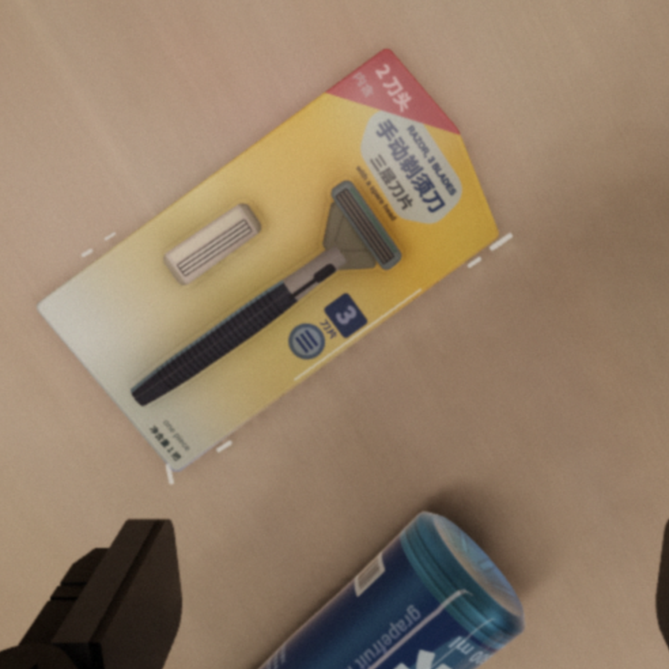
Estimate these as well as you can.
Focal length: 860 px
Right now, the surface at (x=200, y=176) is 0.253 m from the gripper tips.
Right now, the yellow blister pack near (x=362, y=219) is 0.225 m from the gripper tips.
Right now, the surface at (x=643, y=393) is 0.266 m from the gripper tips.
